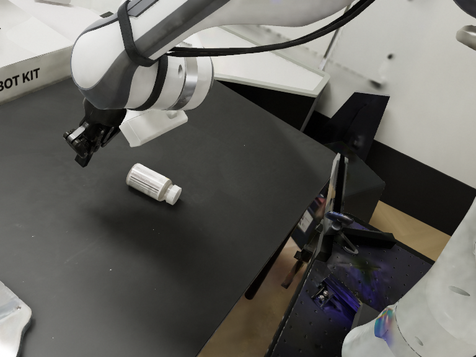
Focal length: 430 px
**Question:** Estimate the actual length of the white bottle near [155, 191]. (in millimetres)
**Answer:** 92

**Question:** the white bottle near [155, 191], width
(in millimetres)
**Answer:** 50

